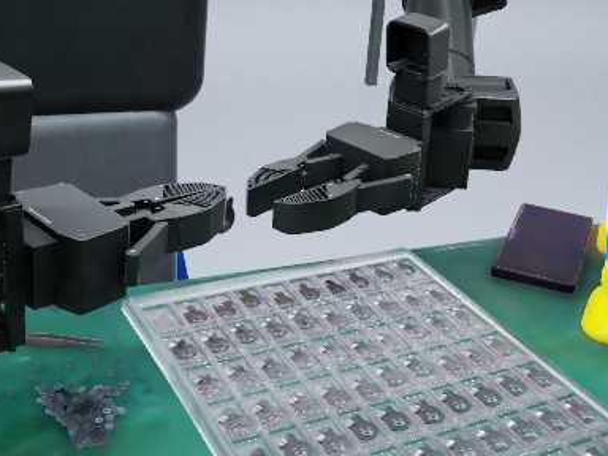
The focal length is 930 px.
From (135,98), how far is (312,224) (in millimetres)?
240

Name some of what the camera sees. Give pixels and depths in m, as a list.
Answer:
- dark grey tweezers (64, 341): 0.728 m
- dark rectangular phone (535, 230): 0.966 m
- compartment tray (453, 353): 0.746 m

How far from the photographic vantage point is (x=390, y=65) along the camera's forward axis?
31.92 inches

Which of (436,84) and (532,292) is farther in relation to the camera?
(532,292)

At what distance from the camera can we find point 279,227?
2.366ft

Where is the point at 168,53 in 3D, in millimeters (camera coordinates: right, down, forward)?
(-123, -159, 847)

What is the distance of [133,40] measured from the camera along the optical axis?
0.829 metres

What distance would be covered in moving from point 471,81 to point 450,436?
419 mm

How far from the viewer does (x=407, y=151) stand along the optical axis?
30.68 inches

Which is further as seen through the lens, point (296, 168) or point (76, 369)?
point (296, 168)

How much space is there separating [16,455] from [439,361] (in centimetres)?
32.1

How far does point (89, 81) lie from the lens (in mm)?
835

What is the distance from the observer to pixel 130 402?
676 mm

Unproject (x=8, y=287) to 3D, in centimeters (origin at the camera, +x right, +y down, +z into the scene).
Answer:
(-17.8, 3.6, 56.3)

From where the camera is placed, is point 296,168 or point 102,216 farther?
point 296,168

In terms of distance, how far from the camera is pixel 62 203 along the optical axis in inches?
23.69

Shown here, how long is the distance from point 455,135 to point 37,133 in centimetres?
38.3

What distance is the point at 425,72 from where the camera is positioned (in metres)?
0.811
